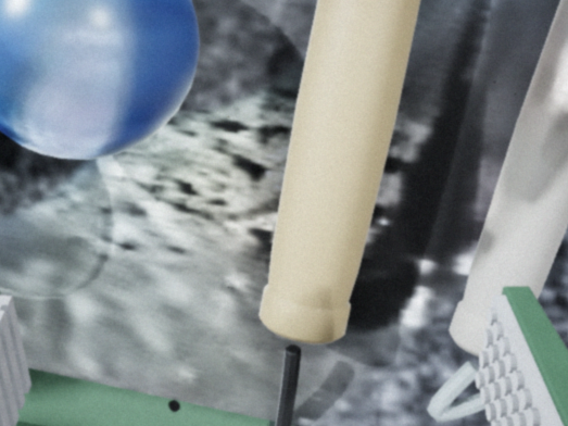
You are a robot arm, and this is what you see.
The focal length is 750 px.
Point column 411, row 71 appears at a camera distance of 22 cm.
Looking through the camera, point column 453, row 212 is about 22 cm away.
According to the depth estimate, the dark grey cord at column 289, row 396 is 23 cm from the camera.
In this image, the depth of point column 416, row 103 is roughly 22 cm.
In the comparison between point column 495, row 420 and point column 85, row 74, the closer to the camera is point column 495, row 420.
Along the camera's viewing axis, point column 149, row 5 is 18 cm out.
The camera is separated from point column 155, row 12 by 19 cm.
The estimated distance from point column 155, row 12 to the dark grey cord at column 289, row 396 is 12 cm.
